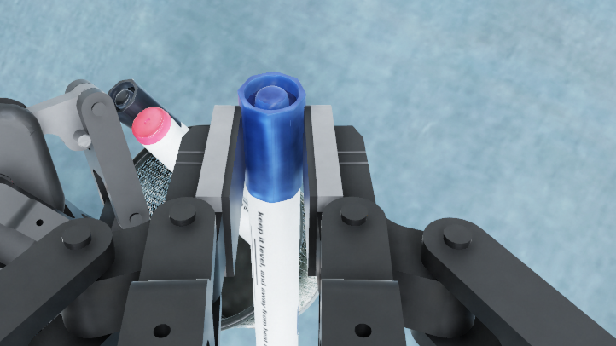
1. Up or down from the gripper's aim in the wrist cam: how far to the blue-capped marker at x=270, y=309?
down 0.067 m
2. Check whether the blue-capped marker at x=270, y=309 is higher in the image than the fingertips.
no
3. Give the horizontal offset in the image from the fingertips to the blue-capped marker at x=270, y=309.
left 0.002 m
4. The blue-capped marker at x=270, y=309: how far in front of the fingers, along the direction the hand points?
0.010 m
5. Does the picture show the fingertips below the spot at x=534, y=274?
no
